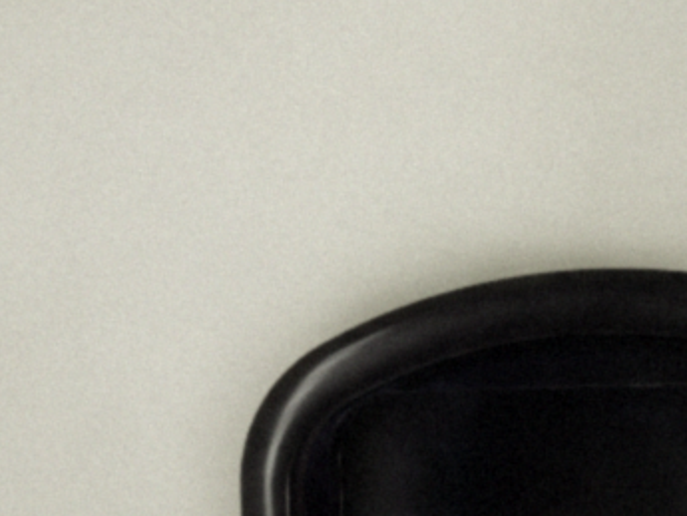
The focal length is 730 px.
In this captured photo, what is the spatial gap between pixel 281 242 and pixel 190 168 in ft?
0.097

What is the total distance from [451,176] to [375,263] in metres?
0.028

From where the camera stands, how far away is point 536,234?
174 mm

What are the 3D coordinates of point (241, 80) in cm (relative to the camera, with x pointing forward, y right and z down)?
(18.6, -2.5, -4.4)

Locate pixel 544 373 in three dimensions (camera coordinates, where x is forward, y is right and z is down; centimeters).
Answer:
(15.1, 4.3, 2.5)

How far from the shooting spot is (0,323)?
19.8 centimetres

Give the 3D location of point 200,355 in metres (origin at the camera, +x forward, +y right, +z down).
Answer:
(0.189, -0.036, 0.025)

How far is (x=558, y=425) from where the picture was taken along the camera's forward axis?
17.1 cm

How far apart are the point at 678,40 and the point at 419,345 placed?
97 mm

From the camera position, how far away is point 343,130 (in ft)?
0.596

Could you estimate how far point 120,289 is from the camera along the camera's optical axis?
193 mm

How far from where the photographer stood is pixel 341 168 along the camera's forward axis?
0.182 m

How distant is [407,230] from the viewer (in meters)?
0.180

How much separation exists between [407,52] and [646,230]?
7.2 centimetres

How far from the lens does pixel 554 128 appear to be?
6.80 inches

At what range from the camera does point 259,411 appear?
157 millimetres
